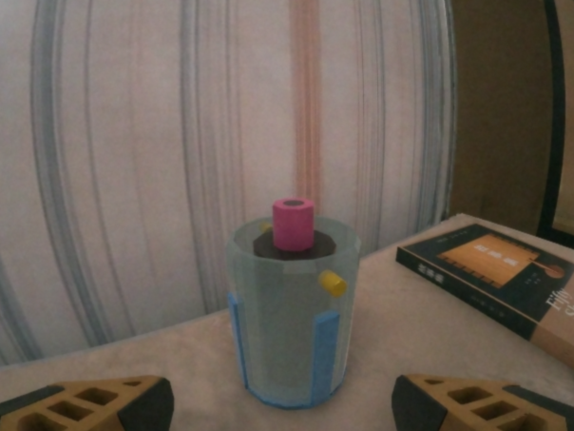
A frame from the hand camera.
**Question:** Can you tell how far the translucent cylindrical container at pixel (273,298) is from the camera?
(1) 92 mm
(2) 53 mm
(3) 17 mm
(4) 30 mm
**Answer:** 1

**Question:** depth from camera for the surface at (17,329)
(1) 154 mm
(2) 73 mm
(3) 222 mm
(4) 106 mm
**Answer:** 1

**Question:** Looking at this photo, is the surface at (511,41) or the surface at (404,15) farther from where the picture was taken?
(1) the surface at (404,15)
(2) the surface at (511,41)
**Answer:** 2

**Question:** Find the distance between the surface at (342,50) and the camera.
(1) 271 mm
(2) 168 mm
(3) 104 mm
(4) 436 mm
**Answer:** 1

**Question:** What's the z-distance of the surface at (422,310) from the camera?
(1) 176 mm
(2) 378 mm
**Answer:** 1

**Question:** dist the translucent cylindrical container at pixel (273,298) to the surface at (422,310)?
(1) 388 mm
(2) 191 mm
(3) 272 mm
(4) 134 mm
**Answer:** 4

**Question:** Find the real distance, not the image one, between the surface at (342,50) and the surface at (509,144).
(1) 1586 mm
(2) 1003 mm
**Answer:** 1

